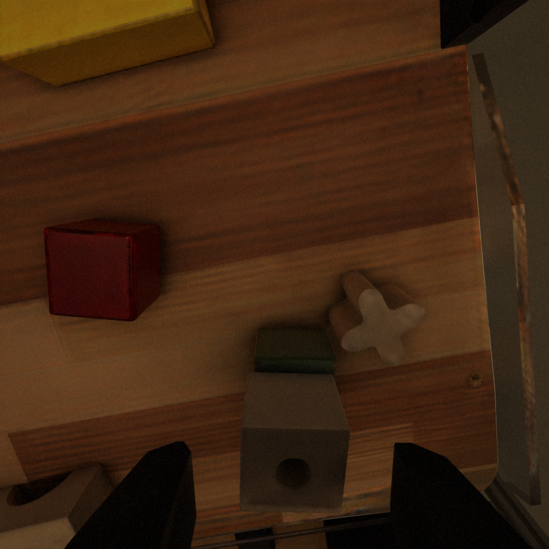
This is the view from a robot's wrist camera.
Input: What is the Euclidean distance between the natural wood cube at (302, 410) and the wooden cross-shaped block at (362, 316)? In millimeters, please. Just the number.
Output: 38
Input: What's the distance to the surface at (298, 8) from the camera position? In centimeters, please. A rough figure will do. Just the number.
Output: 12
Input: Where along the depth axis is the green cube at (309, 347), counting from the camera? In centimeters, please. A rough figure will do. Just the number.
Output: 13
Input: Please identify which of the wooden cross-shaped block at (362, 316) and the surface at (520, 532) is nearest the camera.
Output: wooden cross-shaped block at (362, 316)
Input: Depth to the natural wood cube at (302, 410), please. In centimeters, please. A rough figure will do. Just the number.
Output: 10
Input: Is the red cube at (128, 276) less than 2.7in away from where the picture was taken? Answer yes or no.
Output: No
